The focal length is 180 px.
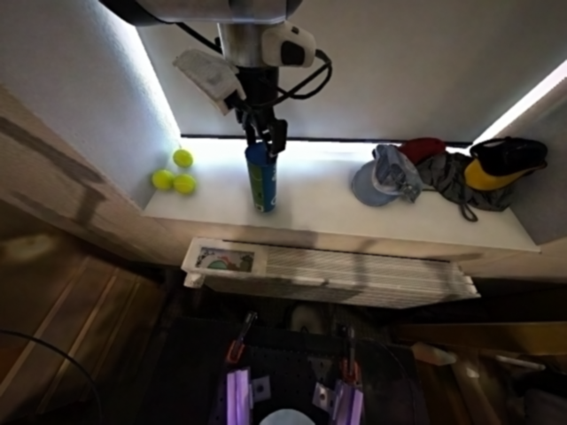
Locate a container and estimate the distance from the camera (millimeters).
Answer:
(257, 177), 430 millimeters

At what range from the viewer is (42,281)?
0.589 metres

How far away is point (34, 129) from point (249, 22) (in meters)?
0.464

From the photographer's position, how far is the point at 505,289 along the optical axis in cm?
95.6

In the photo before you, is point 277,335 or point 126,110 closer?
point 277,335

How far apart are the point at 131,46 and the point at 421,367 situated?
65.19 inches

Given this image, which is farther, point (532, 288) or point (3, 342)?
point (532, 288)

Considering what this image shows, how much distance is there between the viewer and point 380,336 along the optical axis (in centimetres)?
106.5

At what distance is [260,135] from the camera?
13.02 inches

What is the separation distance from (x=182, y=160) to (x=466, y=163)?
3.533 feet

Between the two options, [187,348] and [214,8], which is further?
[187,348]

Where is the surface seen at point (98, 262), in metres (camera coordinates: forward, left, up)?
(0.763, 0.790, -0.214)

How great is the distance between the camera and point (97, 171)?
0.416m

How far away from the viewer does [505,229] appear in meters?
0.578

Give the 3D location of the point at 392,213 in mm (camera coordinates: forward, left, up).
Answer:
(592, -363, -4)

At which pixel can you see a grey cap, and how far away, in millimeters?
(379, 173), 658 millimeters

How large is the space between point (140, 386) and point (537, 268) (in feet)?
6.051

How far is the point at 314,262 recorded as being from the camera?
664 mm

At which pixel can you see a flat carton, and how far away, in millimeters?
(120, 345), 817 millimeters

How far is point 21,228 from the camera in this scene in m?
0.529
